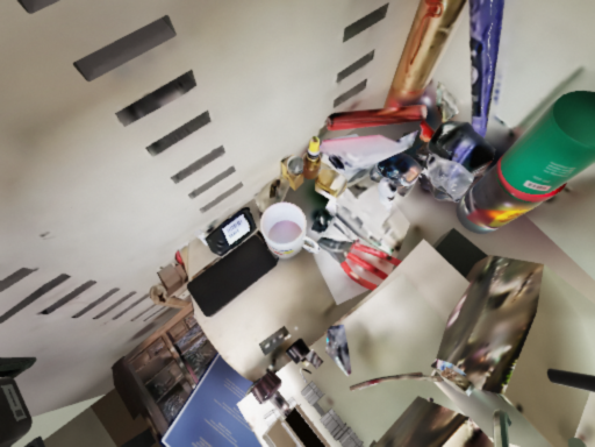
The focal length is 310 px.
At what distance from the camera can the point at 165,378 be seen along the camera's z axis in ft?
2.557

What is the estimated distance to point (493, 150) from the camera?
536 millimetres

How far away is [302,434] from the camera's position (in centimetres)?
30.6

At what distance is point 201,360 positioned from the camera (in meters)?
0.778

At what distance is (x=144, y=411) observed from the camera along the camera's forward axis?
75.1 cm

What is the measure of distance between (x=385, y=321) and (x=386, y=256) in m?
0.155

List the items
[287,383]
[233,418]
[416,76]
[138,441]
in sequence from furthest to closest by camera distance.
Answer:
[138,441]
[233,418]
[416,76]
[287,383]

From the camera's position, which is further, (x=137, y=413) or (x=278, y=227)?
(x=137, y=413)

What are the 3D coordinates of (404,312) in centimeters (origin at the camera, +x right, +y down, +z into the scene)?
(16.8, 13.9, 48.4)

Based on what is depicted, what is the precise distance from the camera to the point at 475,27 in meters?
0.454

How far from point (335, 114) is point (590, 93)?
1.196 ft

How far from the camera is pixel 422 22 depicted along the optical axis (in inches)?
19.21

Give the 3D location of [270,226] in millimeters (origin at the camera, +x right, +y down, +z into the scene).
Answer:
(-55, 6, 624)

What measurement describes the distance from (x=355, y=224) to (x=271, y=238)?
0.174 meters

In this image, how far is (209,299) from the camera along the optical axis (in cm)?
59.1

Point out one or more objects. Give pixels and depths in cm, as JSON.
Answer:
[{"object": "black barcode box", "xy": [241, 226], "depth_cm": 61.3}, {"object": "red-handled pliers", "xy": [329, 245], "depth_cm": 62.4}, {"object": "green spray can", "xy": [557, 136], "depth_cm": 38.3}, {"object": "white papers", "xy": [388, 224], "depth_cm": 64.1}, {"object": "white mug", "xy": [287, 227], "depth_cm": 63.7}]

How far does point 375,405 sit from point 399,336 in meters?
0.102

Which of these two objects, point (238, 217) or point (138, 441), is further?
point (138, 441)
